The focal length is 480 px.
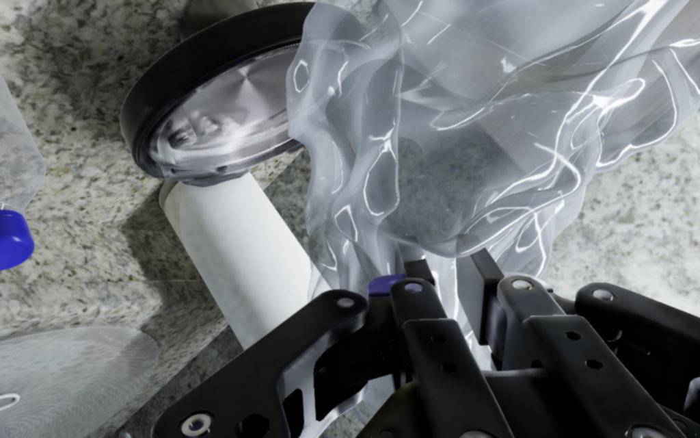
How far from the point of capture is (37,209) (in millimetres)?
481

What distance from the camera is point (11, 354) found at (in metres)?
0.43

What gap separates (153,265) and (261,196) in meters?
0.16

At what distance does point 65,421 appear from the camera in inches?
24.14

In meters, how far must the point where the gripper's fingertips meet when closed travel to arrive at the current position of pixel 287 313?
0.33

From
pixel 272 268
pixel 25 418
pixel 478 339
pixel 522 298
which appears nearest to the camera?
pixel 522 298

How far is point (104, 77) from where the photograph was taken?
412 mm

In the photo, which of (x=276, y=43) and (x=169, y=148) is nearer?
(x=276, y=43)

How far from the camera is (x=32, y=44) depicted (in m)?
0.35

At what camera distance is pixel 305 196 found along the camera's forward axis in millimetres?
678

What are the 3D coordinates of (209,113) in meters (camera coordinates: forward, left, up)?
(0.463, 0.136, 0.102)

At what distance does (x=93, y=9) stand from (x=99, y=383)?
43.8cm

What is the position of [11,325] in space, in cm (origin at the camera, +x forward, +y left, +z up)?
(40.3, 28.5, -8.9)

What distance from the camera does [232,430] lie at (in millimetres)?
79

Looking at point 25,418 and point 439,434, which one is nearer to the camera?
point 439,434

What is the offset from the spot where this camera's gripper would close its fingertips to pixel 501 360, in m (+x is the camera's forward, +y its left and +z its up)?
(-0.042, -0.011, -0.023)

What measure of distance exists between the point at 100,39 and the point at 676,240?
1.859ft

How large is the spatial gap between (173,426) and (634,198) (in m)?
0.54

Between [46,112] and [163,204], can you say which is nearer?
[46,112]

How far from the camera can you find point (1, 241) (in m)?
0.24

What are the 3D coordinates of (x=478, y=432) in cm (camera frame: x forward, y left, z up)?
(7.1, -1.9, -3.2)

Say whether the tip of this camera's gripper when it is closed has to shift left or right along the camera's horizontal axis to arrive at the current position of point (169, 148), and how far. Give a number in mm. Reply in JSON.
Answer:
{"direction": "left", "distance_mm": 194}

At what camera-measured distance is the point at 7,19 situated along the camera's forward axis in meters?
0.33

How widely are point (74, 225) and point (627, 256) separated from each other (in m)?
0.59

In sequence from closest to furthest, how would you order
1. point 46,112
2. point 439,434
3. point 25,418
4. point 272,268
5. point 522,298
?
point 439,434, point 522,298, point 46,112, point 272,268, point 25,418

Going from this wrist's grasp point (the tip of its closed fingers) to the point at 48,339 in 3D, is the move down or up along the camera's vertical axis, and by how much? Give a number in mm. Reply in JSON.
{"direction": "down", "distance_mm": 96}

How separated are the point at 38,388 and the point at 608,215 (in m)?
0.63
